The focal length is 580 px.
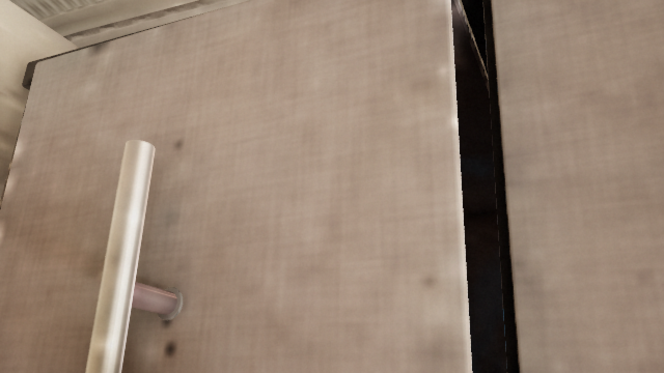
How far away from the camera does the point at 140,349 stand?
0.194 m

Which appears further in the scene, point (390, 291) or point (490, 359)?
point (490, 359)

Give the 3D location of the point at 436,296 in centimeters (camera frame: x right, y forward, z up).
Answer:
(2.8, 15.7, -3.0)

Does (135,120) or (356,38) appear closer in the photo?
(356,38)

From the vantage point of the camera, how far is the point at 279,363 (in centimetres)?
17.0

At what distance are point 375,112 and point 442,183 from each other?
0.114 feet

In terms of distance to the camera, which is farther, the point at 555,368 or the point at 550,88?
the point at 550,88

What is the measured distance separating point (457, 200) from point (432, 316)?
0.033 m

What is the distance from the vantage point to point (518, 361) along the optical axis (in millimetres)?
168

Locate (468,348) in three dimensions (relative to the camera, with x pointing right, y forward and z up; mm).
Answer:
(35, 150, -42)

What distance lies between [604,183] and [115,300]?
14.9 centimetres

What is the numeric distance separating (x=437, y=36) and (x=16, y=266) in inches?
7.38

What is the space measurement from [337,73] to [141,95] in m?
0.089

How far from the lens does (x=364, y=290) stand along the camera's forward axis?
16.7 centimetres

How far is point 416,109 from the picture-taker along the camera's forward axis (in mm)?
180

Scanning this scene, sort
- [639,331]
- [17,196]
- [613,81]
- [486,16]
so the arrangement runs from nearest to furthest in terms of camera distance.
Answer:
[639,331] → [613,81] → [486,16] → [17,196]

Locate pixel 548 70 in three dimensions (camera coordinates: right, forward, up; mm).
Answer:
(72, 194, 39)

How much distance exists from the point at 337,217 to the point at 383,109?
0.038m

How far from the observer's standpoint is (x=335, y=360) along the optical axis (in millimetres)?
163

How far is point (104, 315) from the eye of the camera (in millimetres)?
166

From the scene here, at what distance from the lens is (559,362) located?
0.162m

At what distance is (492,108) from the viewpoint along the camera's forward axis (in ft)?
0.672

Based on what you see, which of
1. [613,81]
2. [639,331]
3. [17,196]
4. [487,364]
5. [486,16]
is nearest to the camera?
[639,331]
